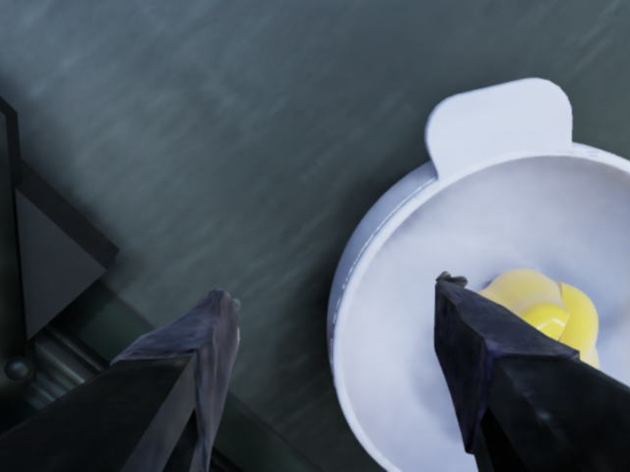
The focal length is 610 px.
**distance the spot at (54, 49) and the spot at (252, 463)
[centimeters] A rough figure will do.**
17 centimeters

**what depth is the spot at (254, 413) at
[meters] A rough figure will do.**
0.24 meters

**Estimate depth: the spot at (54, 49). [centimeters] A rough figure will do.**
19 centimeters

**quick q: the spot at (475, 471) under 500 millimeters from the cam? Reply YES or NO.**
YES

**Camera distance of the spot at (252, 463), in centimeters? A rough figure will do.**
25 centimeters

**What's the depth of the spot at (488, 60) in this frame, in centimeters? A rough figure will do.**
21 centimeters

